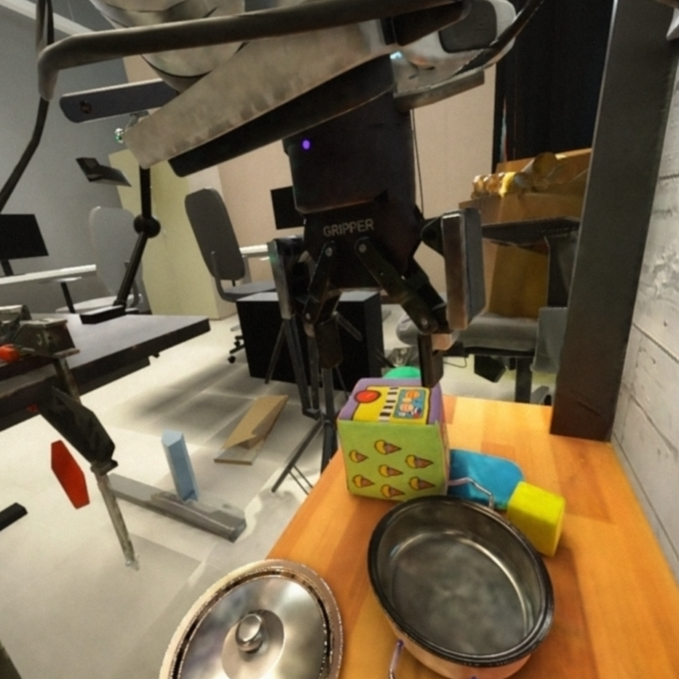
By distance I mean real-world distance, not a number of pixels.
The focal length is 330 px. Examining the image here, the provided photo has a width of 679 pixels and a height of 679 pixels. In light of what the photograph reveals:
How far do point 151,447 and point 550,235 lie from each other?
1.586 meters

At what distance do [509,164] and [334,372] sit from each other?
3.718 feet

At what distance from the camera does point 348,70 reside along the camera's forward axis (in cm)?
9.3

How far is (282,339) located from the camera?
1562 millimetres

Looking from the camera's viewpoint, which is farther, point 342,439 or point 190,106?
point 342,439

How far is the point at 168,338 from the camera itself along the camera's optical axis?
0.372 meters

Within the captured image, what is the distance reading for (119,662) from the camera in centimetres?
68.9

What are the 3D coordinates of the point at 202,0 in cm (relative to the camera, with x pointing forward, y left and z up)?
(16.9, 7.2, 17.9)

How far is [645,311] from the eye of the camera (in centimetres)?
26.3

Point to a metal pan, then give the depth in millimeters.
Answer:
(491,586), 211 millimeters

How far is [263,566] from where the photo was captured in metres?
0.235

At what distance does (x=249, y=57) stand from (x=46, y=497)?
162.8 centimetres

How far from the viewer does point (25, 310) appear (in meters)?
0.333

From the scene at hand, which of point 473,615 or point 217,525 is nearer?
point 473,615

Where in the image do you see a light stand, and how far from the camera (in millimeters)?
(327, 423), 728 millimeters

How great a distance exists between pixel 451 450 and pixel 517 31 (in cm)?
29.9

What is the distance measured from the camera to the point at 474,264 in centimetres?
17.2

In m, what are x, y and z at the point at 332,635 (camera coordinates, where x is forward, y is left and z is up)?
(0.192, 0.004, -0.168)
